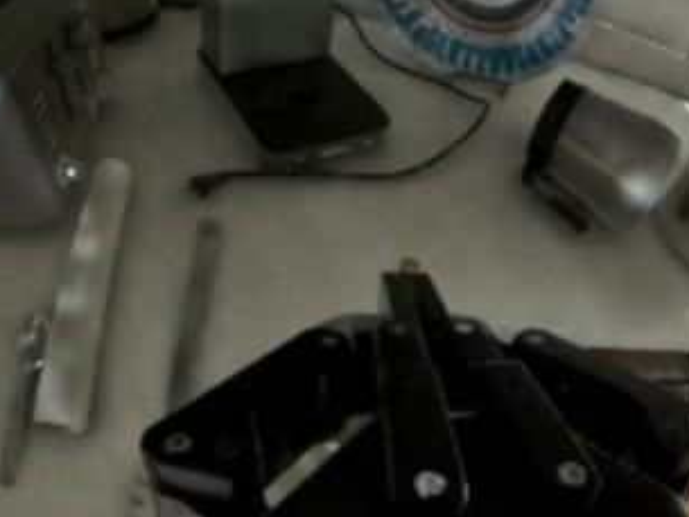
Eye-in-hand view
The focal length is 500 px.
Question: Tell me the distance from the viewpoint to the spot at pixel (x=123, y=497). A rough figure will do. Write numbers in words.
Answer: Thirty-three centimetres.

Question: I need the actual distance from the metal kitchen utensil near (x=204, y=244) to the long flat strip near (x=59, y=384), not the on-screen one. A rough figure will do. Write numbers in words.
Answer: Twenty centimetres.

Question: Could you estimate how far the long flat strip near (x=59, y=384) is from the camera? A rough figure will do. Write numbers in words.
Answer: Thirty-four centimetres.

